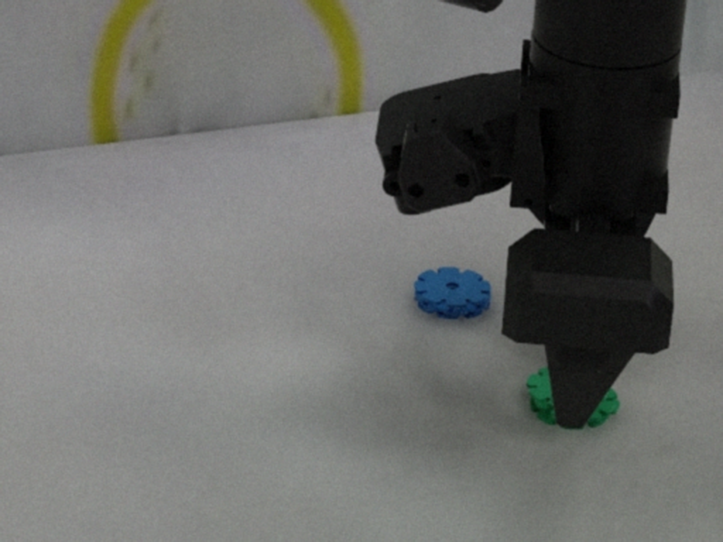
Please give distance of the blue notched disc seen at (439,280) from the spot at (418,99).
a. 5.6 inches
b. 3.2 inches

a. 5.6 inches

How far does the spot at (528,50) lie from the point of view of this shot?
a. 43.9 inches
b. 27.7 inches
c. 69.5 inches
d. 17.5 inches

a. 43.9 inches

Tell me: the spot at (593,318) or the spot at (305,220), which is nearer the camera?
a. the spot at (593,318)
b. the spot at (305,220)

a. the spot at (593,318)

